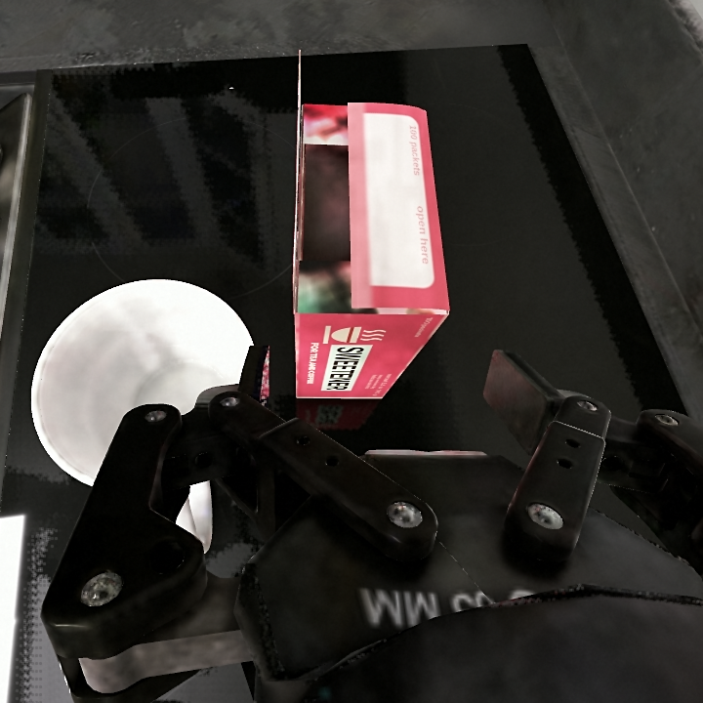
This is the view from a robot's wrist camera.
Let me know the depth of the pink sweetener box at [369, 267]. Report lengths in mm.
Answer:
186
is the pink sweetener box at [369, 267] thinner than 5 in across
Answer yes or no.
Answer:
Yes.
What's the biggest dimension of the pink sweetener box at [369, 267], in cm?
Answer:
18
